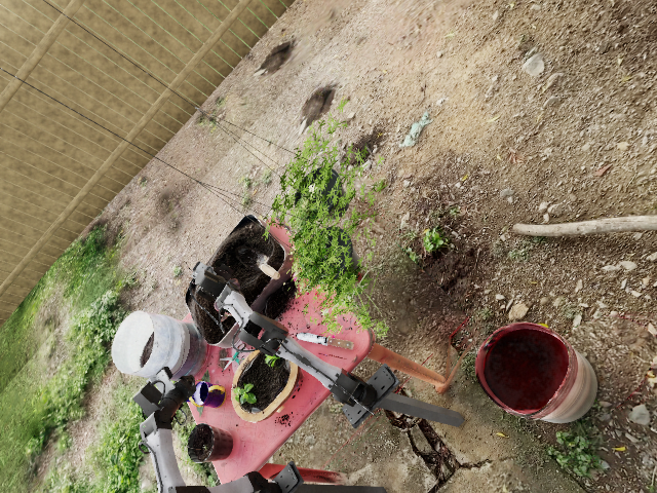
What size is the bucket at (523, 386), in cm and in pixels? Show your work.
Physical size ≈ 44.3 cm
Opposite edges: (490, 334), (579, 417)
Apparent size = √((579 - 490)² + (417 - 334)²) = 122 px
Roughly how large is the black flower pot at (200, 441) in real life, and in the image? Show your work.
Physical size ≈ 16.1 cm
Opposite edges: (188, 444), (232, 439)
Apparent size = √((232 - 188)² + (444 - 439)²) = 44 px
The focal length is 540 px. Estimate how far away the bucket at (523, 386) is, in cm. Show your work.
Depth = focal length · physical size / apparent size = 540 · 44.3 / 122 = 196.1 cm
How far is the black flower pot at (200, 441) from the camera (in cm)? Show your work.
Depth = focal length · physical size / apparent size = 540 · 16.1 / 44 = 197.6 cm
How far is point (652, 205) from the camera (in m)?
2.090
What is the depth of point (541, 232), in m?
2.253
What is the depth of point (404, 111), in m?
3.035
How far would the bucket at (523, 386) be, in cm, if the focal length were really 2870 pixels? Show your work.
Depth = focal length · physical size / apparent size = 2870 · 44.3 / 122 = 1042.1 cm
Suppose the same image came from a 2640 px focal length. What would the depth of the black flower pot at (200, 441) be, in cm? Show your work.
Depth = focal length · physical size / apparent size = 2640 · 16.1 / 44 = 966.0 cm
